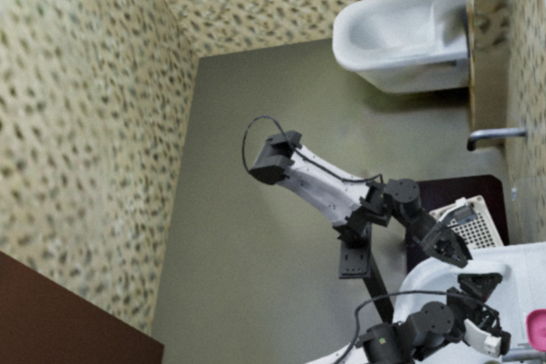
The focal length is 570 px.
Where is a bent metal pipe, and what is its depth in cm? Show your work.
Position in the image: (506, 133)
Endpoints: (466, 142), (526, 130)
Apparent size = √((526 − 466)² + (142 − 130)²) = 61 px
Physical size ≈ 18.2 cm
Depth = focal length × physical size ÷ apparent size = 570 × 18.2 ÷ 61 = 170.1 cm
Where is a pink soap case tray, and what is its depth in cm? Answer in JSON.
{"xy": [541, 342], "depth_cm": 105.1}
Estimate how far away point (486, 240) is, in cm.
172.8
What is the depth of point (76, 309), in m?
1.84
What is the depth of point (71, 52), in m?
2.04
